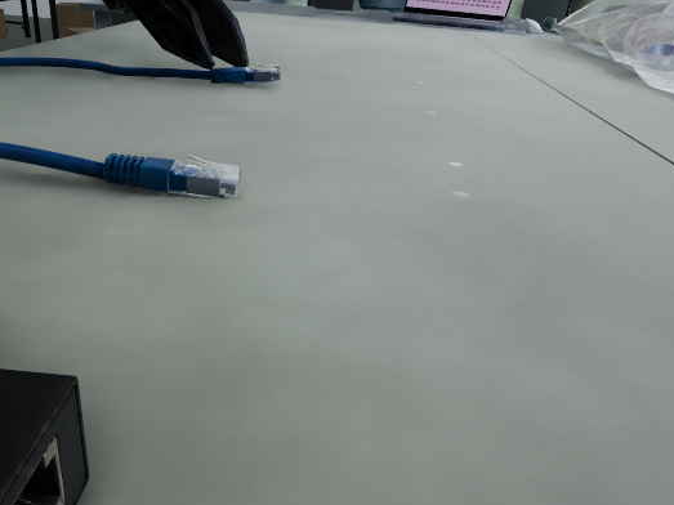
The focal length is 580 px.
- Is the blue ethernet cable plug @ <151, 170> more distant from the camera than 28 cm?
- nope
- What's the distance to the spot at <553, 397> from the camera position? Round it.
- approximately 11 cm
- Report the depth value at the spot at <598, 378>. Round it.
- approximately 12 cm
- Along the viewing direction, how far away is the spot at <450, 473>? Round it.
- approximately 9 cm
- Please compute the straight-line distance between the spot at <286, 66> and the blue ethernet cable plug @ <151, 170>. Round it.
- approximately 28 cm
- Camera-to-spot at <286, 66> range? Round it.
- approximately 43 cm
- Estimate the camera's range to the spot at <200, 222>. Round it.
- approximately 16 cm
